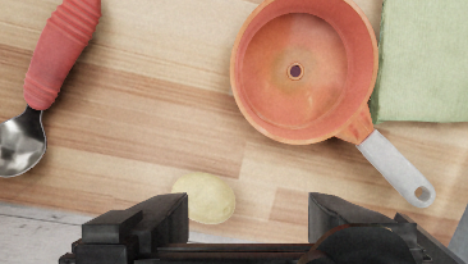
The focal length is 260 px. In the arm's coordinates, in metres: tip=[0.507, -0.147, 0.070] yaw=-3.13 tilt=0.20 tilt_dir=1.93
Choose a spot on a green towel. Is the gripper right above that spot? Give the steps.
Green towel: at (450, 33)
Where the gripper would land: (242, 162)
Gap right in the picture ≈ 0.131 m
Gap up in the picture ≈ 0.085 m
Picture right, in the arm's axes = (cos(yaw), sin(yaw)) = (cos(-3.13), sin(-3.13)) = (-1.000, -0.012)
Picture up, in the arm's axes = (-sin(yaw), cos(yaw)) = (0.012, -1.000)
Move = gap right × picture right + gap up × picture up = 0.131 × (-1.000, -0.012) + 0.085 × (0.012, -1.000) = (-0.130, -0.087) m
Target = tip + move = (0.507, -0.147) + (-0.130, -0.087) = (0.377, -0.234) m
Length of the move = √((-0.130)² + (-0.087)²) = 0.156 m
Lined up (within 0.02 m)? 0.156 ≥ 0.02, so no
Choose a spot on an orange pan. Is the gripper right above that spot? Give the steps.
Orange pan: at (308, 33)
Where the gripper would land: (242, 162)
Gap right in the picture ≈ 0.044 m
Gap up in the picture ≈ 0.087 m
Picture right, in the arm's axes = (cos(yaw), sin(yaw)) = (cos(-3.13), sin(-3.13)) = (-1.000, -0.012)
Picture up, in the arm's axes = (-sin(yaw), cos(yaw)) = (0.012, -1.000)
Move = gap right × picture right + gap up × picture up = 0.044 × (-1.000, -0.012) + 0.087 × (0.012, -1.000) = (-0.043, -0.088) m
Target = tip + move = (0.507, -0.147) + (-0.043, -0.088) = (0.464, -0.235) m
Length of the move = √((-0.043)² + (-0.088)²) = 0.098 m
Lined up (within 0.02 m)? 0.098 ≥ 0.02, so no
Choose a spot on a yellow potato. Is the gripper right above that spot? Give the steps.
Yellow potato: at (207, 198)
Where the gripper would land: (242, 162)
Gap right in the picture ≈ -0.023 m
Gap up in the picture ≈ -0.013 m
Picture right, in the arm's axes = (cos(yaw), sin(yaw)) = (cos(-3.13), sin(-3.13)) = (-1.000, -0.012)
Picture up, in the arm's axes = (-sin(yaw), cos(yaw)) = (0.012, -1.000)
Move = gap right × picture right + gap up × picture up = -0.023 × (-1.000, -0.012) + (-0.013) × (0.012, -1.000) = (0.023, 0.013) m
Target = tip + move = (0.507, -0.147) + (0.023, 0.013) = (0.530, -0.134) m
Length of the move = √(0.023² + 0.013²) = 0.026 m
Lined up (within 0.02 m)? 0.026 ≥ 0.02, so no
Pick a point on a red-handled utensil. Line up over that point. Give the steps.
Red-handled utensil: at (78, 10)
Where the gripper would land: (242, 162)
Gap right in the picture ≈ -0.092 m
Gap up in the picture ≈ 0.096 m
Picture right, in the arm's axes = (cos(yaw), sin(yaw)) = (cos(-3.13), sin(-3.13)) = (-1.000, -0.012)
Picture up, in the arm's axes = (-sin(yaw), cos(yaw)) = (0.012, -1.000)
Move = gap right × picture right + gap up × picture up = -0.092 × (-1.000, -0.012) + 0.096 × (0.012, -1.000) = (0.093, -0.095) m
Target = tip + move = (0.507, -0.147) + (0.093, -0.095) = (0.600, -0.242) m
Length of the move = √(0.093² + (-0.095)²) = 0.133 m
Already lined up (within 0.02 m)? 0.133 ≥ 0.02, so no
